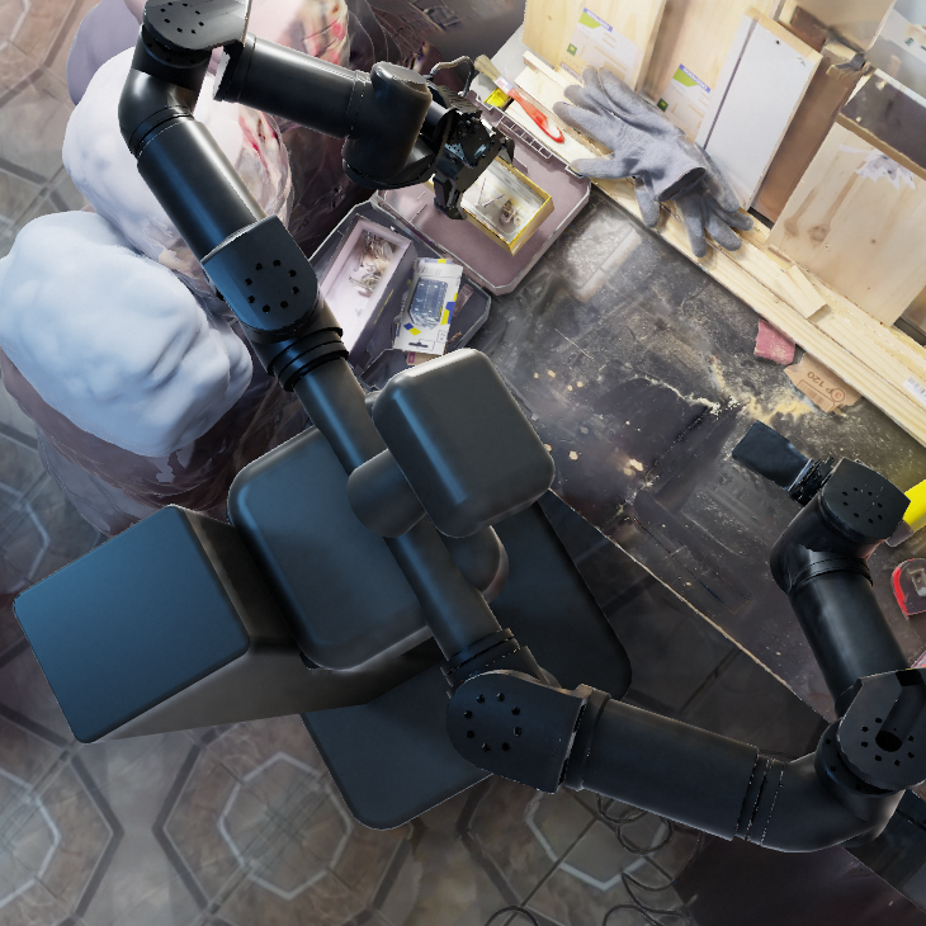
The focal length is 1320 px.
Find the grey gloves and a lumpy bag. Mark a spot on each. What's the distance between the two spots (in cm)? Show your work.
Grey gloves: pixel (662, 163), depth ≈ 169.0 cm
Lumpy bag: pixel (99, 324), depth ≈ 164.2 cm
Difference across the image ≈ 74.3 cm
Depth difference = 169.0 − 164.2 = 4.8 cm
Distance = √(difference across the image² + depth difference²) = √(74.3² + 4.8²) = 74.5 cm
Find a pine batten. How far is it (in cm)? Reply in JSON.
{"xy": [901, 407], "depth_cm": 166.3}
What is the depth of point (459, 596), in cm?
123.5
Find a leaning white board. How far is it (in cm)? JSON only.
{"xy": [745, 102], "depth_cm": 157.4}
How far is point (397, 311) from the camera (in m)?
1.83
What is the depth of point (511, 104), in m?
1.81
